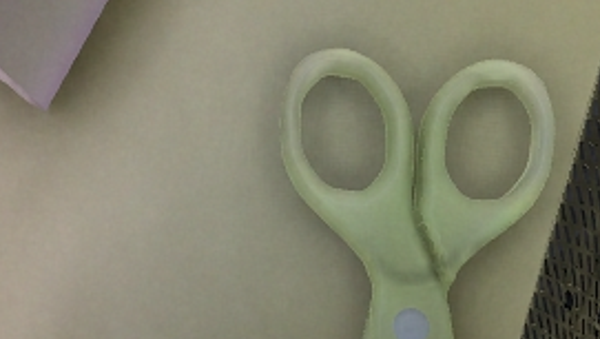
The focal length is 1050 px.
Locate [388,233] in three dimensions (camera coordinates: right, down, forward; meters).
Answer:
(0.020, 0.014, 0.237)

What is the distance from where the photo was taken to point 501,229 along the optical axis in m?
0.239

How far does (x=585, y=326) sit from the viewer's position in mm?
110

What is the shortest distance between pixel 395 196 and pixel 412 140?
0.014m

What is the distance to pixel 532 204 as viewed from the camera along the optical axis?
0.242 metres

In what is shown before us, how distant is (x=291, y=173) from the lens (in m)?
0.239

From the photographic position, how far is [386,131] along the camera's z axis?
9.62 inches

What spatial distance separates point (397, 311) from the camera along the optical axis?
235mm

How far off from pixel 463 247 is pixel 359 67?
46 mm

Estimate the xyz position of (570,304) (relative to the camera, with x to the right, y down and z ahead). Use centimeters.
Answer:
(2.9, 1.4, 11.6)

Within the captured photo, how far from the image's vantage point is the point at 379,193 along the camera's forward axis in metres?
0.238

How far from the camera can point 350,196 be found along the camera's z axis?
0.780ft

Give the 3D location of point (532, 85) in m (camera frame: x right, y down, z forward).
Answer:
(0.053, -0.019, 0.243)

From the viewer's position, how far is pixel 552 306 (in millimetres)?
120
